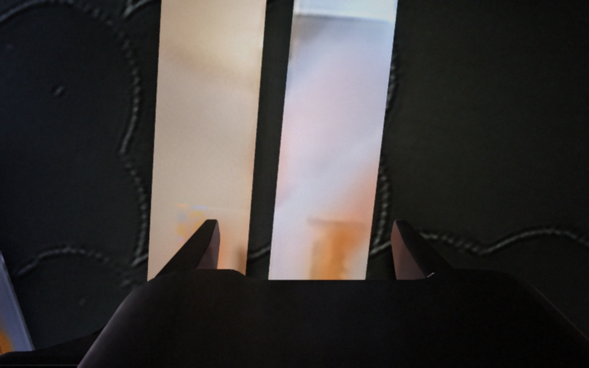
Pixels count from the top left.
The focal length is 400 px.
(1) What depth would a depth sensor at the camera report for point 221,188?
Solution: 7.3 inches.
(2) What's the length of the vector from point 240,229 to point 527,146?
Solution: 5.3 inches.
(3) Q: distance between point 454,54 and point 21,110?
Solution: 7.8 inches.
(4) How far into the scene is point 105,237, counting from the camera?
Solution: 7.7 inches.
